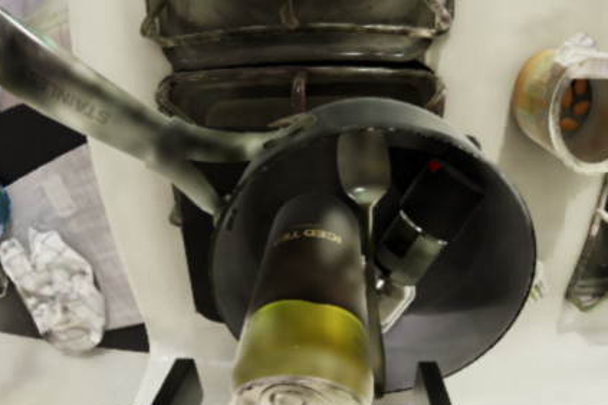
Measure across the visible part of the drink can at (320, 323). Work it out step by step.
Physical span ≈ 5.1 cm
Edges: (244, 320), (367, 326)
Span in pixels = √((367 − 244)² + (326 − 320)²) = 123 px
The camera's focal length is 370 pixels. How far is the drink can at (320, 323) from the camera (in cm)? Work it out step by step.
Distance from the camera = focal length × physical span / span in pixels = 370 × 5.1 / 123 = 15.3 cm
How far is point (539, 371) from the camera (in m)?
0.36
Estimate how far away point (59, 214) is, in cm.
47.9
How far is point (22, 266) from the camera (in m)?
0.49
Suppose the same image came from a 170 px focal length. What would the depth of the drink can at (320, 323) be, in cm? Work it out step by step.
Distance from the camera = focal length × physical span / span in pixels = 170 × 5.1 / 123 = 7.0 cm
